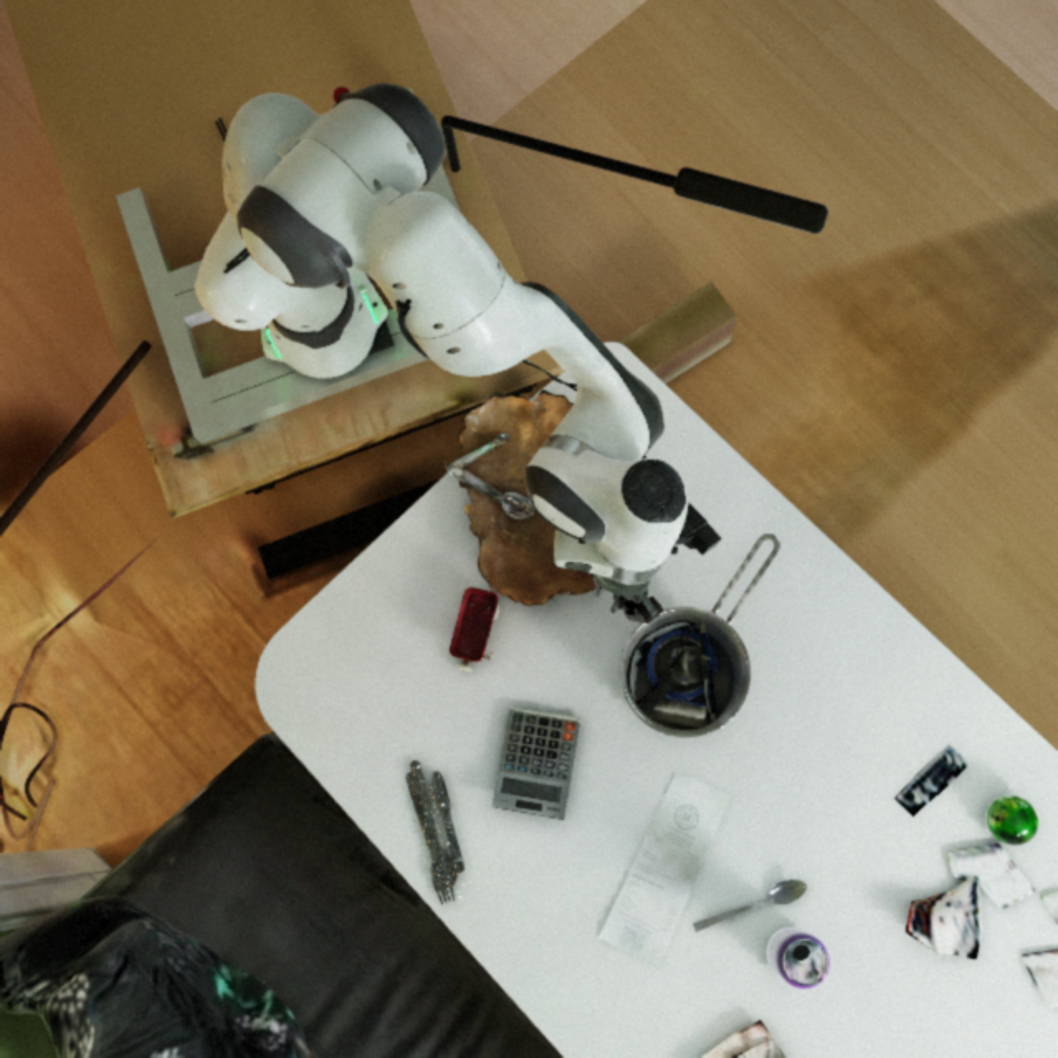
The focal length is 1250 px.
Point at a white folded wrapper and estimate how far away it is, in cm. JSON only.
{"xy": [1014, 888], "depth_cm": 164.9}
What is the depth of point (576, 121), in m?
2.766
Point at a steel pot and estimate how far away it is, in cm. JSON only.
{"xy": [739, 680], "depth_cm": 166.0}
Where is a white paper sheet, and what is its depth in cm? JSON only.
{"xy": [686, 814], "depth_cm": 169.8}
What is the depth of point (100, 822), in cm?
246.6
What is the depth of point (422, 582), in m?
1.792
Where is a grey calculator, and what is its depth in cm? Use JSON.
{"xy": [526, 744], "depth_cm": 171.8}
